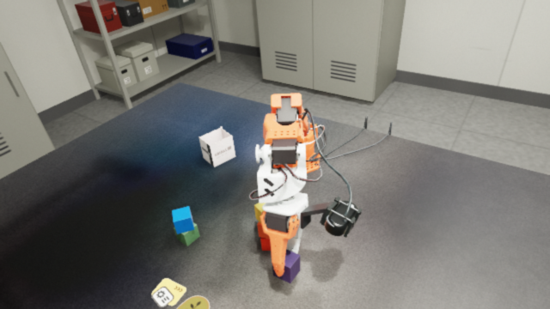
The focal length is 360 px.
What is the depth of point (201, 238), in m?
0.639
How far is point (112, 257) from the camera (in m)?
0.618
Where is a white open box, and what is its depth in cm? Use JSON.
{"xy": [219, 142], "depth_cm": 78.5}
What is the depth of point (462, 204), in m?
0.661
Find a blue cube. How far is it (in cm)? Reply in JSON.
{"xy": [182, 221], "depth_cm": 59.8}
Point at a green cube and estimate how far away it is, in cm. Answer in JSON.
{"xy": [188, 239], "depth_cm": 62.1}
